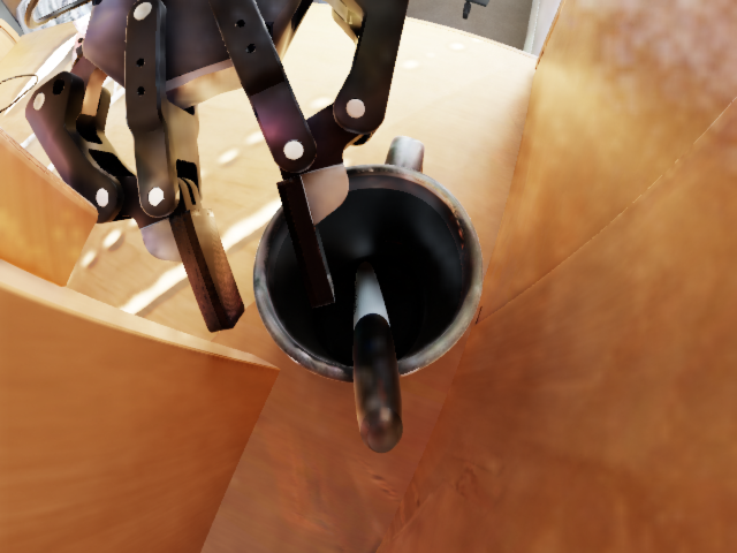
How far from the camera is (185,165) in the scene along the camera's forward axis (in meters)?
0.103

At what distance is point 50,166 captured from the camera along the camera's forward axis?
0.257 m

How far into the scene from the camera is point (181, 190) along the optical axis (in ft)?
0.294

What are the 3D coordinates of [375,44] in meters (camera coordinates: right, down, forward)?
(0.002, -0.063, 0.082)

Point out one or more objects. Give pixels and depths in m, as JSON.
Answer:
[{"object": "utensil", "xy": [366, 303], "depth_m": 0.119}]

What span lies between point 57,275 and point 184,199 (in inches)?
1.79

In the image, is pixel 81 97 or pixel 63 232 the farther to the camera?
pixel 81 97

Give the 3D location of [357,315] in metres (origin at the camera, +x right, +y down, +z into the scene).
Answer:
(-0.004, 0.013, 0.115)

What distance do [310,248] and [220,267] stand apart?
0.032m

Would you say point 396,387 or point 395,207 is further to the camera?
point 395,207

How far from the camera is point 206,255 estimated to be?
9.5 centimetres

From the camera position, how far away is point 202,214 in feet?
0.322

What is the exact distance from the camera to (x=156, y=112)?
75mm

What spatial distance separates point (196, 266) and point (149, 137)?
4.0 centimetres

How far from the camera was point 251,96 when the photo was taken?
0.081 m

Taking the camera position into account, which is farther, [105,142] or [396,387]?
[105,142]

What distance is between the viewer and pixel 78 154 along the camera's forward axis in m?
0.076

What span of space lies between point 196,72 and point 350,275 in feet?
0.431
